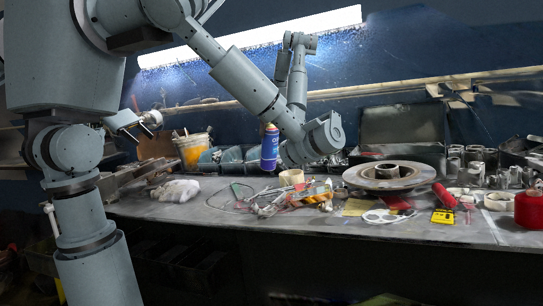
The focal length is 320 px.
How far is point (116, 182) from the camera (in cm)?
134.7
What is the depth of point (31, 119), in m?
0.768
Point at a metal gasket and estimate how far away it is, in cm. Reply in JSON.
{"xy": [379, 213], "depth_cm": 84.9}
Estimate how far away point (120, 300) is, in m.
0.812
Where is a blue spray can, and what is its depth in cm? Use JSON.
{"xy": [265, 153], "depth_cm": 109.0}
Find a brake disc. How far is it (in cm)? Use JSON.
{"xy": [376, 172], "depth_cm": 96.7}
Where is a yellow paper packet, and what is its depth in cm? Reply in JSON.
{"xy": [351, 209], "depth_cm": 90.7}
